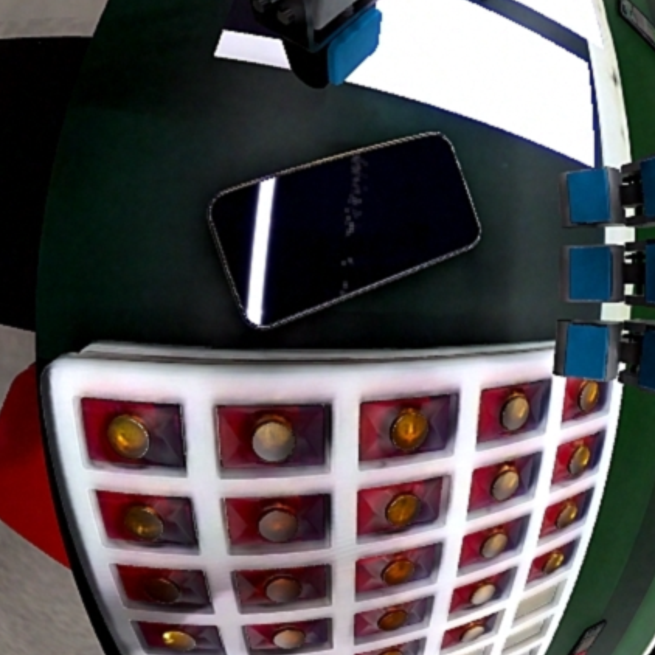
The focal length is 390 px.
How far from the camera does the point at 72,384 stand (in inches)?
6.13

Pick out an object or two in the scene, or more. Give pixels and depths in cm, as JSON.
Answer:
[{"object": "white sheet", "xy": [471, 59], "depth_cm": 22.2}, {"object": "black smartphone", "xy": [356, 233], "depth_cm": 21.1}, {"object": "tray", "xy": [460, 350], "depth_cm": 23.7}, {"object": "white conveyor side rail", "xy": [612, 140], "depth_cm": 26.1}, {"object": "amber-yellow round dome", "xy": [114, 440], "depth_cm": 16.3}]

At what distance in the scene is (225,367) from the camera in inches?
7.03

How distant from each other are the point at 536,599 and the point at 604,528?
147 millimetres

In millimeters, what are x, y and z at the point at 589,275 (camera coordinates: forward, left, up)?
(132, -105, 18)

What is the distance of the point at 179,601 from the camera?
0.184 m

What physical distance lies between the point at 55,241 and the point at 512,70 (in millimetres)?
341

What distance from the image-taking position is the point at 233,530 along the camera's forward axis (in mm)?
186

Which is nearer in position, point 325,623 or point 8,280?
point 325,623

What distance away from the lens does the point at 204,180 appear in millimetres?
200

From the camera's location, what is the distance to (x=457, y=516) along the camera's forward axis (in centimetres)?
20.9

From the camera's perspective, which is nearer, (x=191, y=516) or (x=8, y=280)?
(x=191, y=516)

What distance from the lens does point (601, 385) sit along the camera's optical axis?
9.15 inches

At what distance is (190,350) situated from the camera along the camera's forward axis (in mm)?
204

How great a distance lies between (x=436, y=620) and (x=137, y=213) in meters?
0.326

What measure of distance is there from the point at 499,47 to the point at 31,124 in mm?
700

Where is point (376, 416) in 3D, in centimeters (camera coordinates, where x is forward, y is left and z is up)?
(19.4, -2.4, -4.6)

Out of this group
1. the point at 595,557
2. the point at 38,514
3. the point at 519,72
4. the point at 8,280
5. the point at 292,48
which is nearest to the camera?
the point at 292,48
